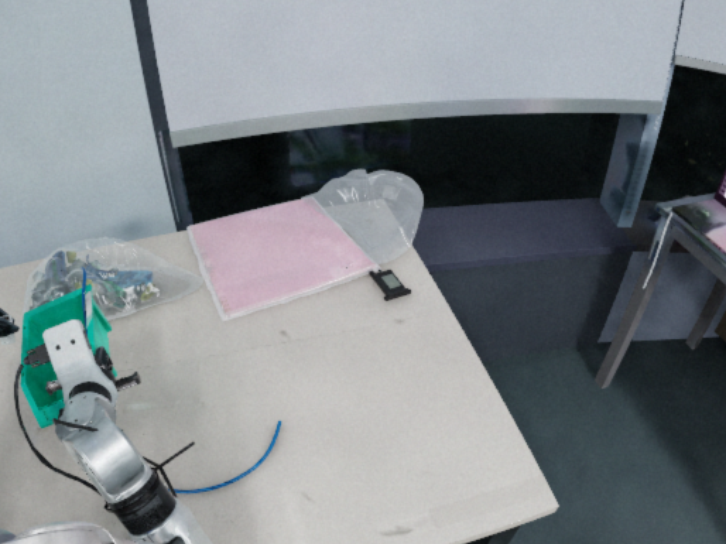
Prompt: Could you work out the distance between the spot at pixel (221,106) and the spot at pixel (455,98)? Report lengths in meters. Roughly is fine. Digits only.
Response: 0.6

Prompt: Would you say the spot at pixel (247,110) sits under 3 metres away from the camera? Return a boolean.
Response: True

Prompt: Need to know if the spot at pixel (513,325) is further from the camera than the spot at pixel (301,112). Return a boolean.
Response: True

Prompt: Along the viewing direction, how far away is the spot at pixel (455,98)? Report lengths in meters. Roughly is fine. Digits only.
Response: 1.3

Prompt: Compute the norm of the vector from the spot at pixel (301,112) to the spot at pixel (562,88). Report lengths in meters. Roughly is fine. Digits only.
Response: 0.7

